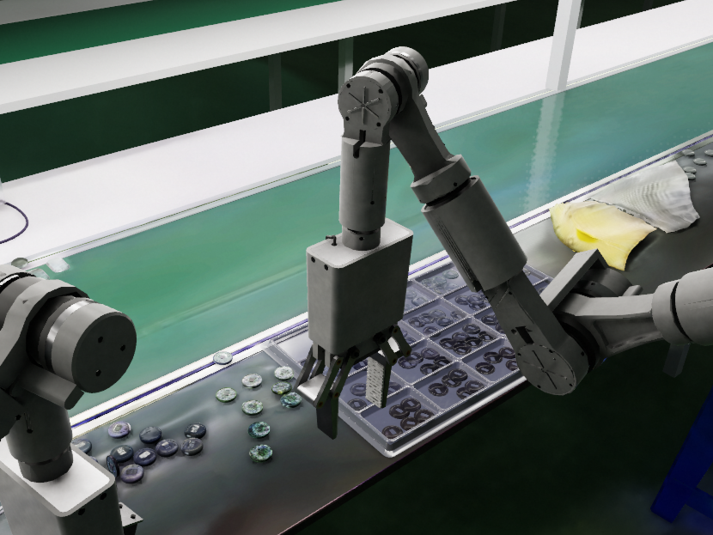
depth to the yellow crumpled sheet at x=601, y=232 ... 1.45 meters
the whitish rumpled sheet at x=659, y=187 distance from viewpoint ... 1.64 meters
pixel x=14, y=337 depth from viewpoint ... 0.41 meters
pixel x=537, y=316 or pixel x=224, y=150 nearer camera ... pixel x=537, y=316
nearer of pixel x=486, y=130 and pixel x=287, y=217 ... pixel x=287, y=217
viewer distance to pixel x=510, y=179 ... 1.72 meters
viewer distance to pixel x=237, y=296 ... 1.30 meters
